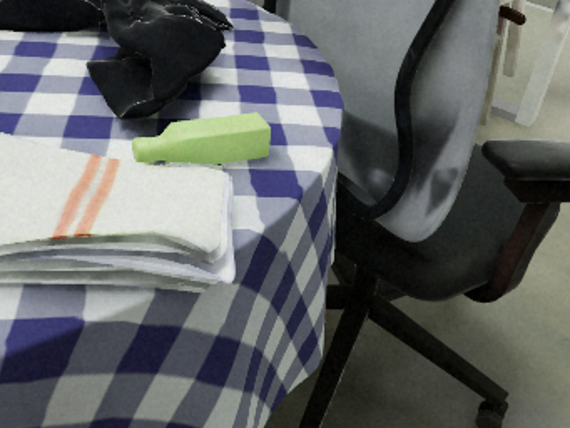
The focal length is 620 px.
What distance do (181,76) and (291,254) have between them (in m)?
0.207

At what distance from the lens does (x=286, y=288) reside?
0.581 m

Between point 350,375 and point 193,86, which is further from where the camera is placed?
point 350,375

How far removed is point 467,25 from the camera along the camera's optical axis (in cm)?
71.5

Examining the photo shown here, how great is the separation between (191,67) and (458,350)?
1037mm

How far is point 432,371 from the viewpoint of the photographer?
1.348 meters

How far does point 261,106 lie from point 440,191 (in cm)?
31.2

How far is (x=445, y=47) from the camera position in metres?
0.742

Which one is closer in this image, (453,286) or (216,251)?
(216,251)

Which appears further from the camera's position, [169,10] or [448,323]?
[448,323]

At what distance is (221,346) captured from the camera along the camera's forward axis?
1.620 feet

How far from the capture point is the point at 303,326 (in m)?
0.667

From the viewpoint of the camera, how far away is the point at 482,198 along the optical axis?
104.6cm

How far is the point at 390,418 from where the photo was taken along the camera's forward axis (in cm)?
123.8

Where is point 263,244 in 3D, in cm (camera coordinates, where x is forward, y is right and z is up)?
(49.7, -1.7, -2.5)

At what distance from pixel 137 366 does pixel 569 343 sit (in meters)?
1.306

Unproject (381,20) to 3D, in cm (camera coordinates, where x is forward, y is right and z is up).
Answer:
(82.0, 13.1, 26.0)
